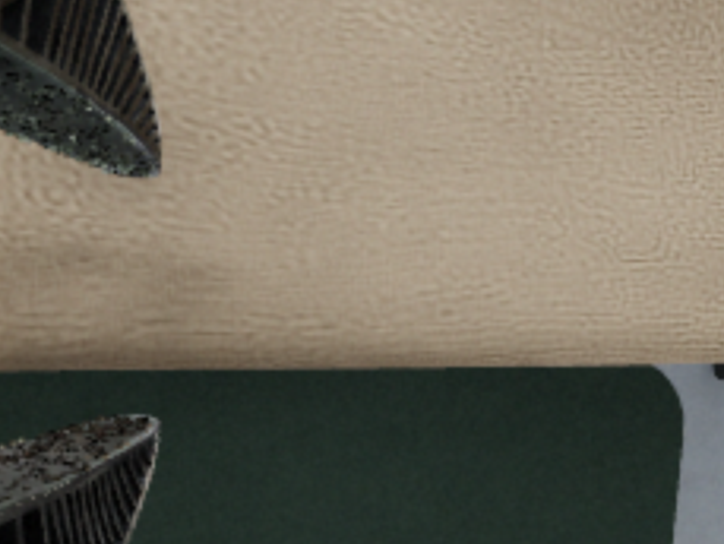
Prompt: Camera distance of the spot at (x=143, y=523), in metres?
Response: Around 0.667 meters.

Prompt: Depth check: which is nearer the camera, the spot at (x=80, y=77) or the spot at (x=365, y=504)?
Response: The spot at (x=80, y=77).

Prompt: I'd like the distance from the camera to the spot at (x=697, y=52). Report lengths in metres.
Response: Around 0.248 meters.

Prompt: So how far is the spot at (x=697, y=52) from the spot at (x=633, y=58), in metres?
Response: Around 0.019 meters.

